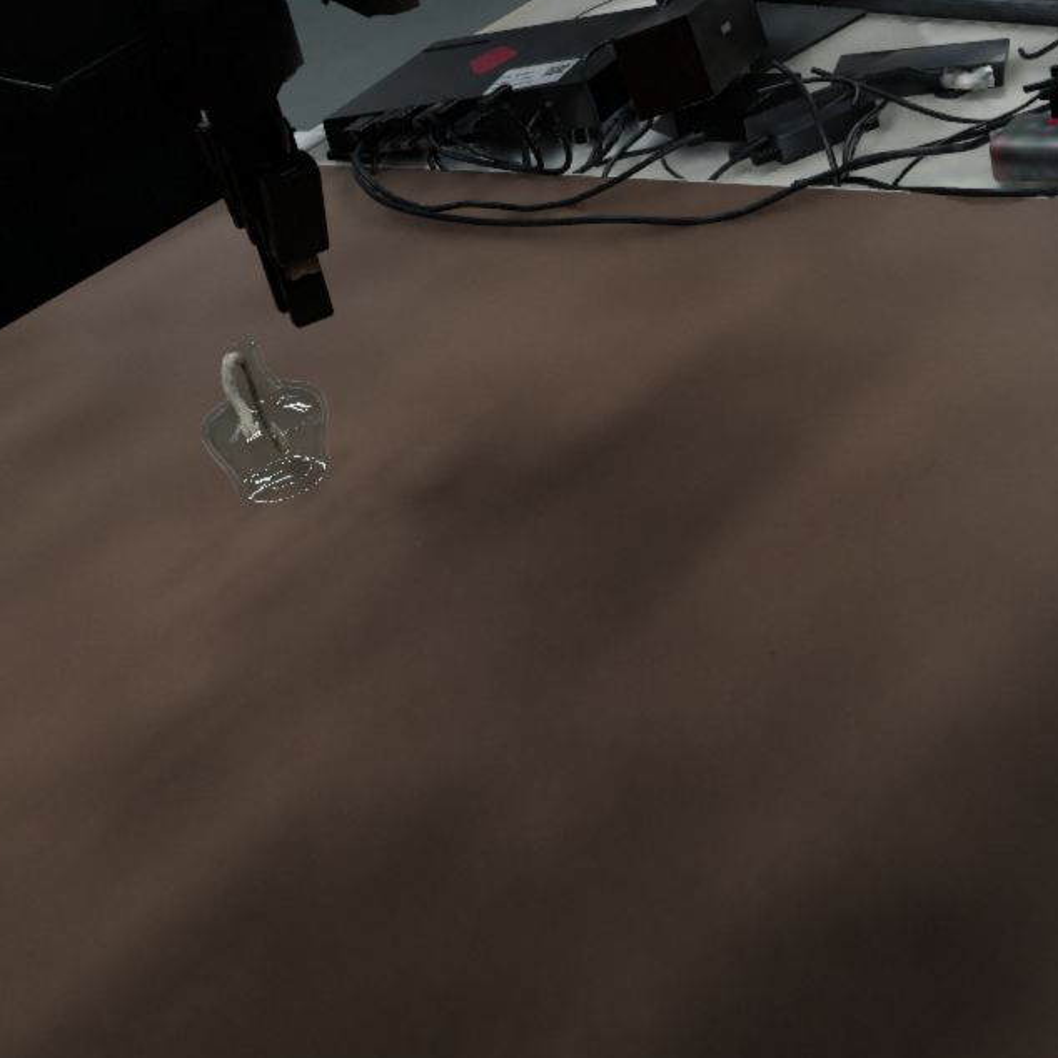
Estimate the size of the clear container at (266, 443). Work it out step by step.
Real span ≈ 9.0 cm
Edge pixels: (262, 354), (267, 503)
Span in the image = √((267 − 262)² + (503 − 354)²) = 149 px
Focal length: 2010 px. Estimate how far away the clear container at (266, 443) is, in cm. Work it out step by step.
Distance from the camera = focal length × real span ÷ span in the image = 2010 × 9.0 ÷ 149 = 121.4 cm
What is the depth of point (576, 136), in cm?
165.8
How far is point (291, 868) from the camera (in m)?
0.889
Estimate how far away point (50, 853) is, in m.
0.946
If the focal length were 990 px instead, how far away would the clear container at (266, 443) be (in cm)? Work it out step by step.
Distance from the camera = focal length × real span ÷ span in the image = 990 × 9.0 ÷ 149 = 59.8 cm
